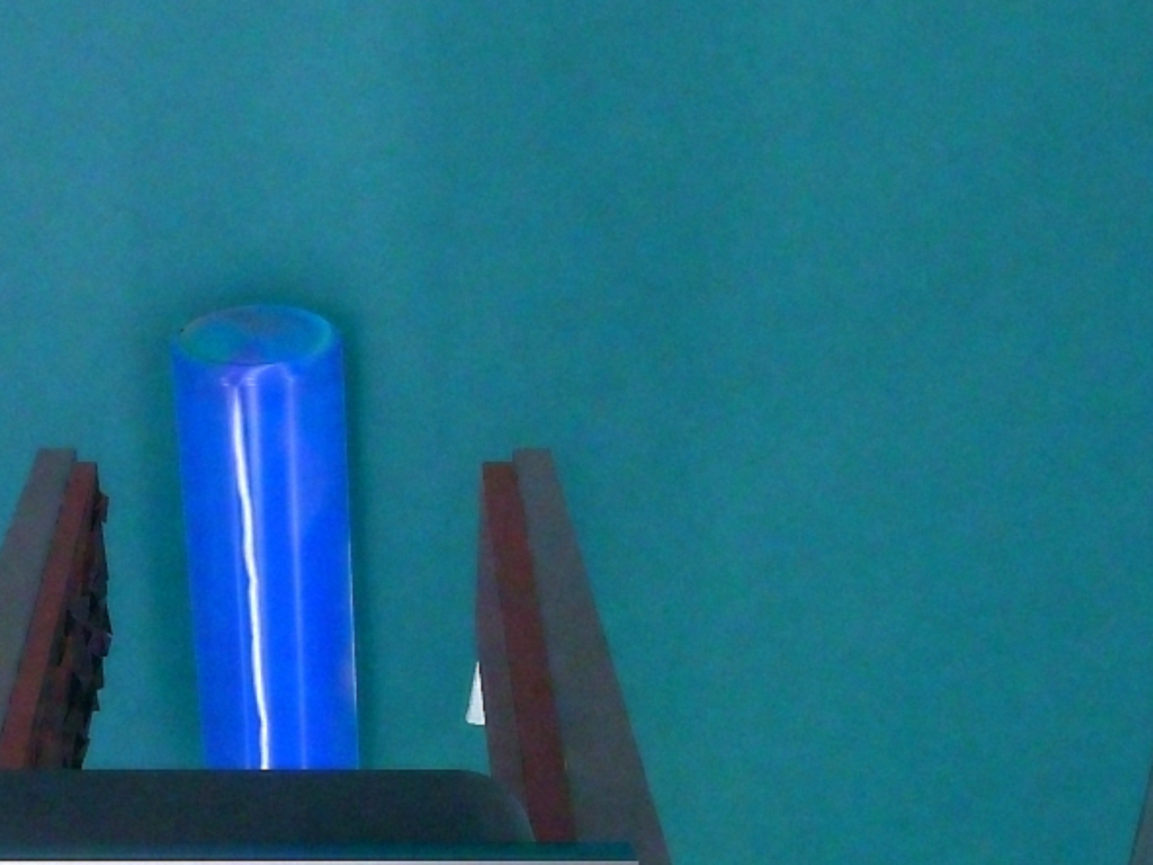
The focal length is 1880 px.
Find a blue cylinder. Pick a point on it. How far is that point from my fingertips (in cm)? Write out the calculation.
Where the fingertips would meet: at (295, 546), depth ≈ 17.8 cm
Blue cylinder: at (250, 491), depth ≈ 19.5 cm
Forward = object depth − fingertip depth = 19.5 − 17.8 = 1.7 cm
Right of the fingertips ≈ -0.5 cm
Down from the fingertips ≈ -0.4 cm
Total distance = √(forward² + right² + down²) = √(1.7² + (-0.5)² + (-0.4)²) = 1.8 cm
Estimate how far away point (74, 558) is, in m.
0.159
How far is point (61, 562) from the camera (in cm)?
15.7
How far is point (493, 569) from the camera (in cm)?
15.8
